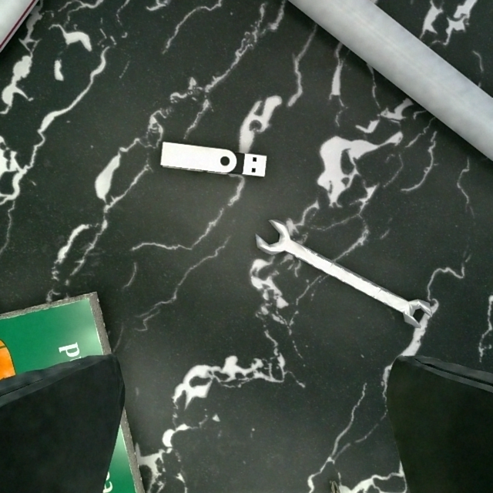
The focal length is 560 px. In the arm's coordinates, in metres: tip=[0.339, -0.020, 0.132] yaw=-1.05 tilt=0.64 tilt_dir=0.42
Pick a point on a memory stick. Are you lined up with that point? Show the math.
Memory stick: pixel (232, 159)
Going straight down, the gripper lands at: (218, 271)
Gap right in the picture ≈ 0.008 m
Gap up in the picture ≈ 0.061 m
Picture right, in the arm's axes = (cos(yaw), sin(yaw)) = (cos(-1.05), sin(-1.05)) = (0.498, -0.867)
Picture up, in the arm's axes = (-sin(yaw), cos(yaw)) = (0.867, 0.498)
Move = gap right × picture right + gap up × picture up = 0.008 × (0.498, -0.867) + 0.061 × (0.867, 0.498) = (0.057, 0.023) m
Target = tip + move = (0.339, -0.020) + (0.057, 0.023) = (0.396, 0.003) m
Length of the move = √(0.057² + 0.023²) = 0.061 m
Lined up (within 0.02 m)? 0.061 ≥ 0.02, so no
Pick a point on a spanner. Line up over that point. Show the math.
Spanner: pixel (338, 274)
Going straight down, the gripper lands at: (218, 271)
Gap right in the picture ≈ 0.068 m
Gap up in the picture ≈ -0.002 m
Picture right, in the arm's axes = (cos(yaw), sin(yaw)) = (cos(-1.05), sin(-1.05)) = (0.498, -0.867)
Picture up, in the arm's axes = (-sin(yaw), cos(yaw)) = (0.867, 0.498)
Move = gap right × picture right + gap up × picture up = 0.068 × (0.498, -0.867) + (-0.002) × (0.867, 0.498) = (0.032, -0.060) m
Target = tip + move = (0.339, -0.020) + (0.032, -0.060) = (0.371, -0.080) m
Length of the move = √(0.032² + (-0.060)²) = 0.068 m
Lined up to begin with (within 0.02 m)? 0.068 ≥ 0.02, so no
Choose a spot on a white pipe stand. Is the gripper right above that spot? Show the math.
White pipe stand: pixel (437, 76)
Going straight down, the gripper lands at: (218, 271)
Gap right in the picture ≈ 0.114 m
Gap up in the picture ≈ 0.104 m
Picture right, in the arm's axes = (cos(yaw), sin(yaw)) = (cos(-1.05), sin(-1.05)) = (0.498, -0.867)
Picture up, in the arm's axes = (-sin(yaw), cos(yaw)) = (0.867, 0.498)
Move = gap right × picture right + gap up × picture up = 0.114 × (0.498, -0.867) + 0.104 × (0.867, 0.498) = (0.147, -0.047) m
Target = tip + move = (0.339, -0.020) + (0.147, -0.047) = (0.486, -0.067) m
Length of the move = √(0.147² + (-0.047)²) = 0.154 m
Lined up (within 0.02 m)? 0.154 ≥ 0.02, so no
